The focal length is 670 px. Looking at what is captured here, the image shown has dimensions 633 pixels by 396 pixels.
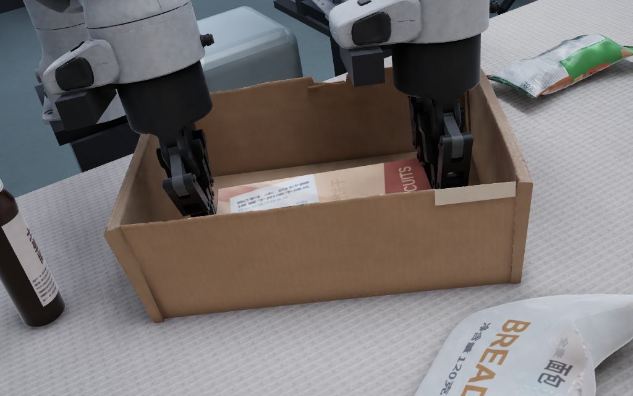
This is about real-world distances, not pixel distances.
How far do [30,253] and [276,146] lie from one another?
0.306 m

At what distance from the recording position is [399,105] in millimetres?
770

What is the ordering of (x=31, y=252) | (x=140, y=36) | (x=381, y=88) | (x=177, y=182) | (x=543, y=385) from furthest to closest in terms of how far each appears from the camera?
1. (x=381, y=88)
2. (x=31, y=252)
3. (x=177, y=182)
4. (x=140, y=36)
5. (x=543, y=385)

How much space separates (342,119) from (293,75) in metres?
0.406

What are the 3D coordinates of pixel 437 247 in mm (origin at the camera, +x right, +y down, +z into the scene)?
(106, 43, 580)

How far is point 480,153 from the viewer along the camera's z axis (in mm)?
720

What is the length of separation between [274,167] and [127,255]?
27.5cm

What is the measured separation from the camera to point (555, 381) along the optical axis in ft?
1.426

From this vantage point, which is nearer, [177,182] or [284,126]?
[177,182]

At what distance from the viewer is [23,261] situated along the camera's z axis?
60.6 centimetres

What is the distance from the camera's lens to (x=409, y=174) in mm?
637

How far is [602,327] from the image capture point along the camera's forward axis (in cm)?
49.1

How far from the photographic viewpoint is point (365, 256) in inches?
23.09

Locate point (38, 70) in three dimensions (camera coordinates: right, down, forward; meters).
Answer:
(-0.396, -0.182, 0.952)

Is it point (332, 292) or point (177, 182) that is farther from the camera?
point (332, 292)

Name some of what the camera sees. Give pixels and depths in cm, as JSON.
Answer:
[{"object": "snack bag", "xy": [543, 74], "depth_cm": 85.1}, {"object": "cardboard box", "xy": [364, 233], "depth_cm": 57.0}]

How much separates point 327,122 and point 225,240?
0.259m

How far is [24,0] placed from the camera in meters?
0.898
